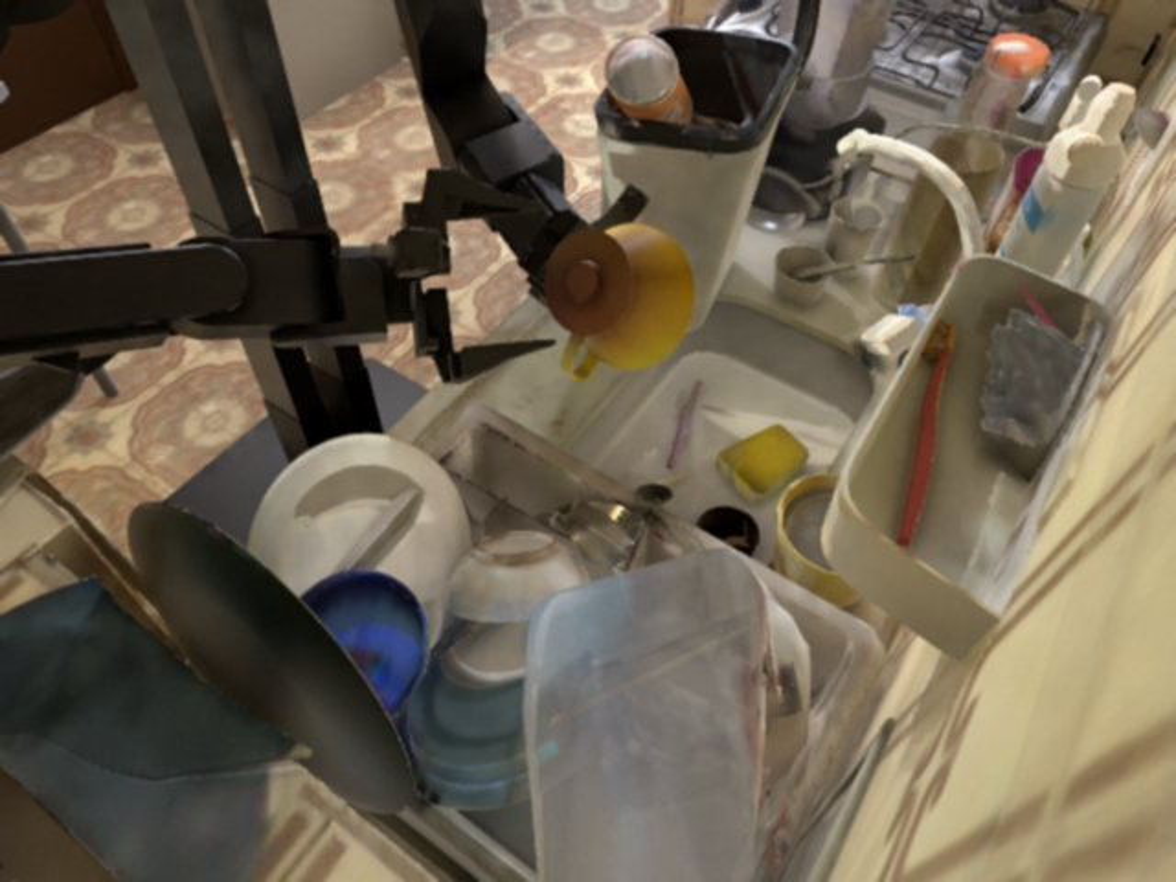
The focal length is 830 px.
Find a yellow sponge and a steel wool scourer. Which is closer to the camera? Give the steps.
Yellow sponge: pixel (768, 463), depth ≈ 106.2 cm
Steel wool scourer: pixel (1039, 397), depth ≈ 50.7 cm
Depths: 50.7 < 106.2
Closer to the camera: steel wool scourer
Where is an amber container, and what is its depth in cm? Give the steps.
Position in the image: (612, 294)
Edge pixels: (549, 312), (694, 282)
Apparent size = √((694 − 549)² + (312 − 282)²) = 148 px
Physical size ≈ 12.3 cm
Distance from the camera = focal length × physical size / apparent size = 830 × 12.3 / 148 = 69.0 cm
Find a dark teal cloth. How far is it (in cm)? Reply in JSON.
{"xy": [140, 699], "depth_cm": 52.4}
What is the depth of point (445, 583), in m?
0.772
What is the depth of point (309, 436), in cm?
128.7
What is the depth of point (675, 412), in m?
1.142
